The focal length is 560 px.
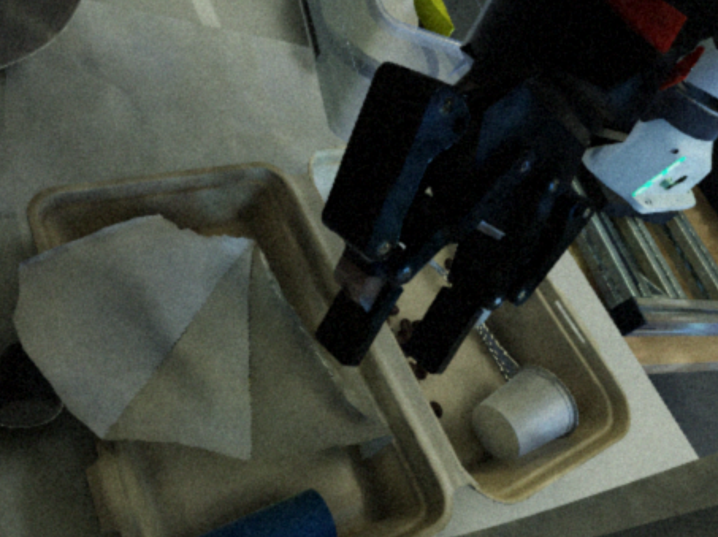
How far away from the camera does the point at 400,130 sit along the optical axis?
0.561 feet

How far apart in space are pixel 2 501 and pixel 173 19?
0.362 metres

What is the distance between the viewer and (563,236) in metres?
0.260

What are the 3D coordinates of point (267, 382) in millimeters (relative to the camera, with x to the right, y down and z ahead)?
(-43, 53, 255)

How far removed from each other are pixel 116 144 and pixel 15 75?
0.073 meters

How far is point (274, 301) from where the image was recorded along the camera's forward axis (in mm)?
299

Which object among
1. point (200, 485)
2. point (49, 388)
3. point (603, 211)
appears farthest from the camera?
point (603, 211)

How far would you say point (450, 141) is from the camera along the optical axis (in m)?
0.178

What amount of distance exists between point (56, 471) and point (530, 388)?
0.840 ft

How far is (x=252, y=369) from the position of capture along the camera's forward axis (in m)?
0.262

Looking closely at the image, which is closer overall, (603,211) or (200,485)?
(200,485)

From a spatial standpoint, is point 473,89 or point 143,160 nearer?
point 473,89

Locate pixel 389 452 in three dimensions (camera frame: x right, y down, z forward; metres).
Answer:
(0.015, 0.093, 0.280)

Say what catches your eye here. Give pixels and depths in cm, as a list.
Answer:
- coffee pod [503,414]: 32.2 cm
- white paper [70,300]: 24.0 cm

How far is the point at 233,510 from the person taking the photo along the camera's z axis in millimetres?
252

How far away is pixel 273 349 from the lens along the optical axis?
0.269m

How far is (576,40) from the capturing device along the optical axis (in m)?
0.182

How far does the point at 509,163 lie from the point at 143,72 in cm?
29.7
